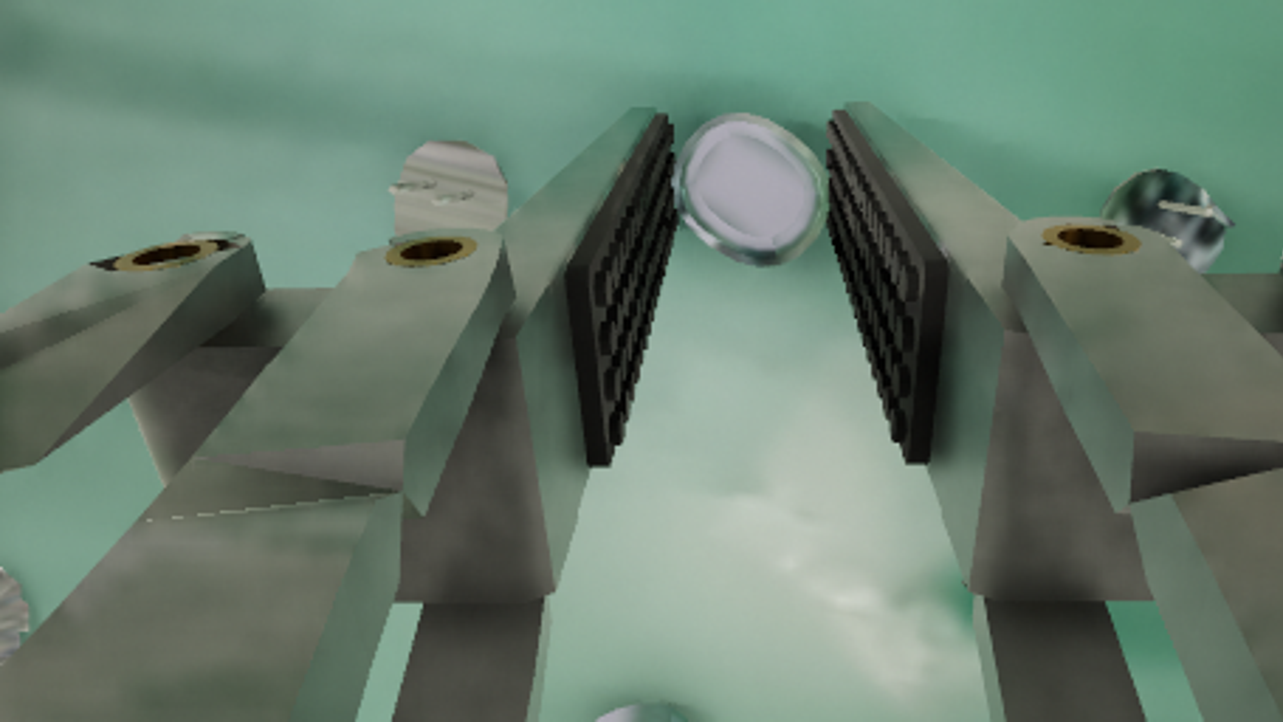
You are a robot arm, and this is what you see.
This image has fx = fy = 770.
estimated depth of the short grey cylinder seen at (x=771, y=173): 13.8 cm
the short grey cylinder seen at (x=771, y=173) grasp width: 2.7 cm
